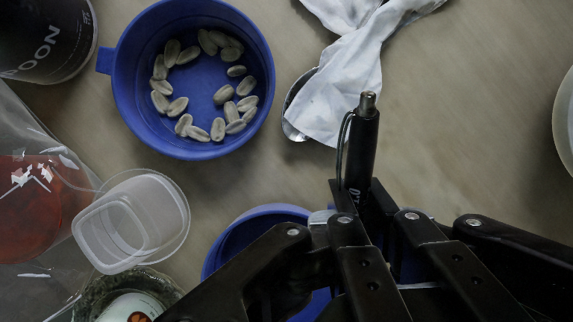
For my lab report, what is the width of the little tub?
7.7 cm.
Q: distance between the black pen at column 362, row 135 and the blue container at column 147, row 30?
19.0 cm.
